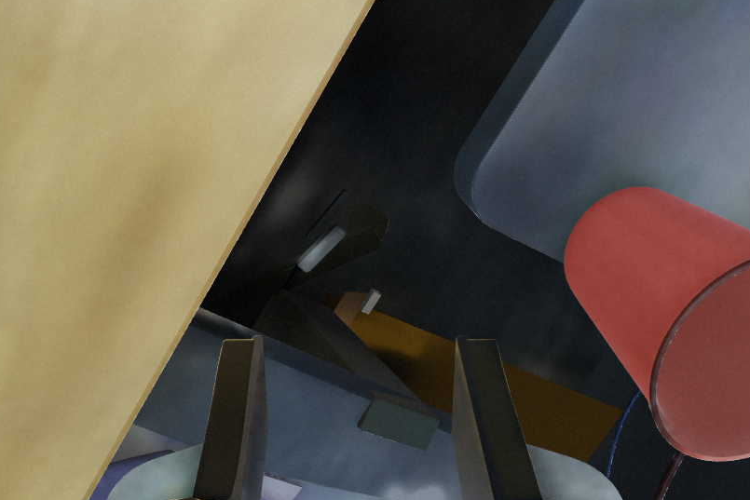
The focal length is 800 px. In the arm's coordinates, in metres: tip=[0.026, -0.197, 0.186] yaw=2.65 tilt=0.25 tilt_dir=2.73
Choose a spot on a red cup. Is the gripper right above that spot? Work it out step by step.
Red cup: at (715, 388)
Spot straight below the gripper: (248, 119)
Error right in the picture: about 0.163 m
Error up in the picture: about -0.100 m
Picture right, in the arm's axes = (cos(yaw), sin(yaw)) = (cos(2.65), sin(2.65)) = (-0.882, 0.472)
Picture up, in the arm's axes = (-sin(yaw), cos(yaw)) = (-0.472, -0.882)
Move = error right * picture right + error up * picture up = 0.163 * (-0.882, 0.472) + (-0.100) * (-0.472, -0.882) = (-0.097, 0.165) m
Target = tip + move = (0.026, -0.197) + (-0.097, 0.165) = (-0.071, -0.032) m
Length of the move = sqrt((-0.097)^2 + 0.165^2) = 0.191 m
Lined up (within 0.02 m)? 0.191 >= 0.02, so no
